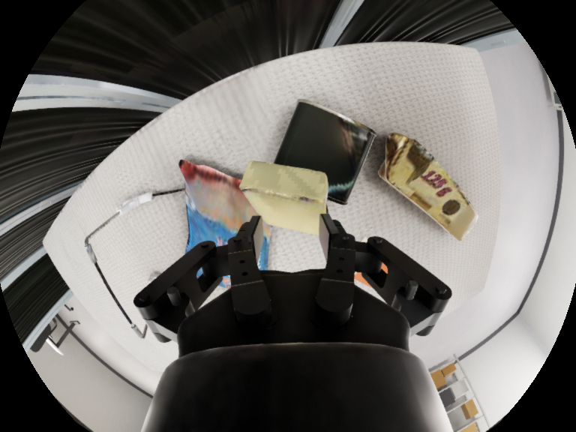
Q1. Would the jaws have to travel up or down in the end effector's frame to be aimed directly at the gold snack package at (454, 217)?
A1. down

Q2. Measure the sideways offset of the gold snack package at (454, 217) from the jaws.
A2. right: 23.8 centimeters

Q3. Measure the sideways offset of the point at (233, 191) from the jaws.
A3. left: 6.9 centimeters

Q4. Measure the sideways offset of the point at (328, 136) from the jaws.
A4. right: 3.6 centimeters

